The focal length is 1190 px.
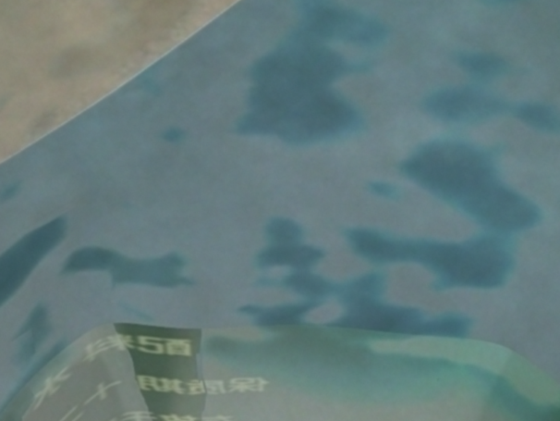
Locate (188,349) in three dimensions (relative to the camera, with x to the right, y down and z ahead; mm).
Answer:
(-8, 12, 103)

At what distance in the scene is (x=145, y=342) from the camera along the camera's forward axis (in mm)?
102

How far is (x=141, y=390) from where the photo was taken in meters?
0.11

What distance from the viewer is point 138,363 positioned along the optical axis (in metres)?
0.11

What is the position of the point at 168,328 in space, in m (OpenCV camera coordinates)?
(-0.009, 0.010, 0.099)

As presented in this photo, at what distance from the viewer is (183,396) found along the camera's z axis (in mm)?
112

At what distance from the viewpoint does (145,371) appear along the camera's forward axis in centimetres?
10.8

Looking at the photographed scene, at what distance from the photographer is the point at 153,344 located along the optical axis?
0.10 metres

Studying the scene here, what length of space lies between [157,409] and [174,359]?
0.01 metres

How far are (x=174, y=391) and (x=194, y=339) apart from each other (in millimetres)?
12

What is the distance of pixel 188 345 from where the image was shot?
0.335 ft

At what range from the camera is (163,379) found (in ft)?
0.36

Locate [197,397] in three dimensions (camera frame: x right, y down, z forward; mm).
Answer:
(-8, 18, 113)

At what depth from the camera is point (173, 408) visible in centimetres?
11.5
